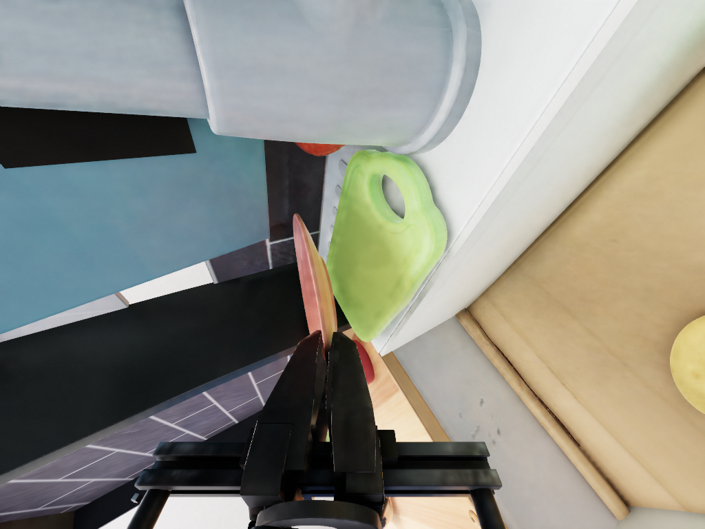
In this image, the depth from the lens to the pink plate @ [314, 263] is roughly 9.5 cm.
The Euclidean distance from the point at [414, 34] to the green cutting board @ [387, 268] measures 8.7 cm.
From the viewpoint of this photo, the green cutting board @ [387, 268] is 12.2 cm away.
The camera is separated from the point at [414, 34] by 6.2 cm.
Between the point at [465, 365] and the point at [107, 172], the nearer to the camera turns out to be the point at [107, 172].
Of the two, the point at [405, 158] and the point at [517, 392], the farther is the point at [517, 392].
